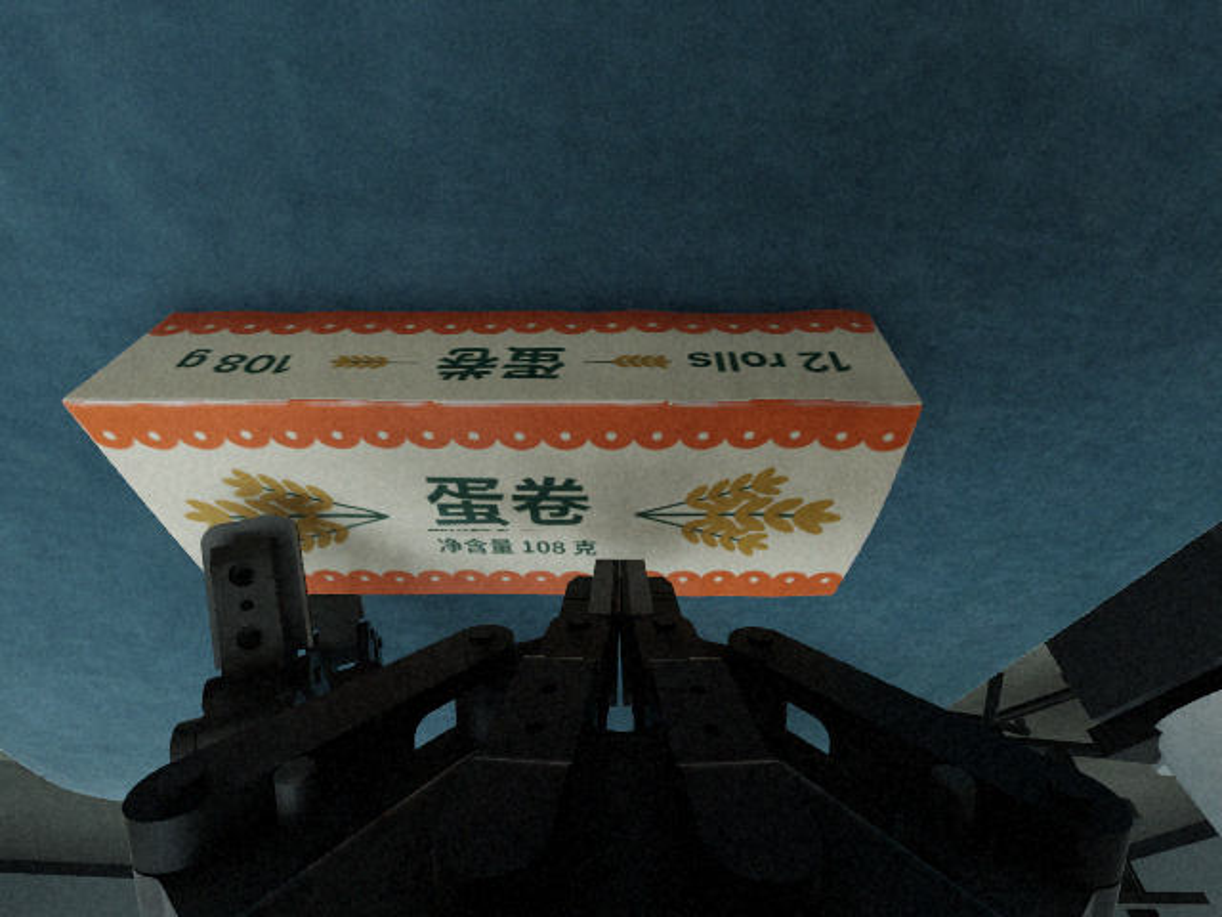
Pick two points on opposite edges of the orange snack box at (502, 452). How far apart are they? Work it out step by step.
True span ≈ 22.1 cm
Edge pixels: (103, 452), (904, 452)
Span in pixels = 904 − 103 = 801 px
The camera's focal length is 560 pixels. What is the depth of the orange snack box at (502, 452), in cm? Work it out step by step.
Distance = focal length × true span / span in pixels = 560 × 22.1 / 801 = 15.5 cm
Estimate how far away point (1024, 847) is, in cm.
6.9
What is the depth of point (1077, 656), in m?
0.42
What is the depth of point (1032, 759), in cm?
7.6
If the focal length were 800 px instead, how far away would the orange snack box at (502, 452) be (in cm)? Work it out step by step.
Distance = focal length × true span / span in pixels = 800 × 22.1 / 801 = 22.1 cm
